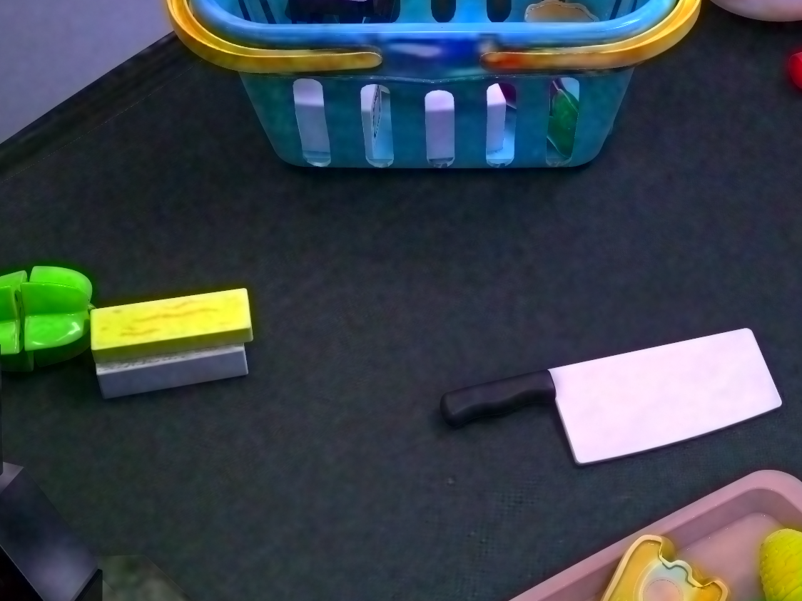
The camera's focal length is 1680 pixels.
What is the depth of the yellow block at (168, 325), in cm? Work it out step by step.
True size ≈ 7.5 cm
Edges: (90, 337), (250, 314)
Size in the image = √((250 - 90)² + (337 - 314)²) = 162 px
Distance from the camera = focal length · true size / size in the image = 1680 · 7.5 / 162 = 77.8 cm
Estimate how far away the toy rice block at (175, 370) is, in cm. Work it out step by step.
True size ≈ 7.0 cm
Edges: (98, 381), (246, 360)
Size in the image = √((246 - 98)² + (381 - 360)²) = 149 px
Distance from the camera = focal length · true size / size in the image = 1680 · 7.0 / 149 = 78.9 cm
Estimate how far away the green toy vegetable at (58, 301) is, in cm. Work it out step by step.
True size ≈ 4.6 cm
Edges: (56, 266), (62, 361)
Size in the image = √((62 - 56)² + (361 - 266)²) = 95 px
Distance from the camera = focal length · true size / size in the image = 1680 · 4.6 / 95 = 81.3 cm
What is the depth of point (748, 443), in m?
0.79
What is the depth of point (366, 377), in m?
0.81
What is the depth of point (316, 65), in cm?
80.1
